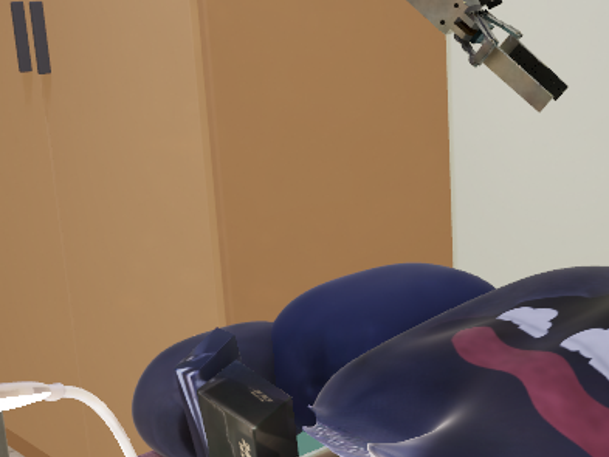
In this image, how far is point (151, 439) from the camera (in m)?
0.87

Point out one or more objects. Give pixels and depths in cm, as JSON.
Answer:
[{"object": "dark blue box", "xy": [223, 343], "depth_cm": 82.8}]

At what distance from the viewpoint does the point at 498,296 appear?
0.85 m

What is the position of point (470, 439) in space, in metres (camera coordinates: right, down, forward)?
(0.094, 0.120, 0.622)

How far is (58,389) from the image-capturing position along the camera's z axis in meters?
0.62

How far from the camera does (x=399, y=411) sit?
72.1 centimetres

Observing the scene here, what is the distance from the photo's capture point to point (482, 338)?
75.8 cm

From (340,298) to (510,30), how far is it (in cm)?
47.5

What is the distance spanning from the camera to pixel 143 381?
88.5 centimetres

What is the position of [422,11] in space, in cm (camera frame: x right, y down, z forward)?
(12.5, -23.0, 117.6)

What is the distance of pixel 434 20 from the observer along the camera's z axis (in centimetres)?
117.3

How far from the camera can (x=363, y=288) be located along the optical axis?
90.6 cm
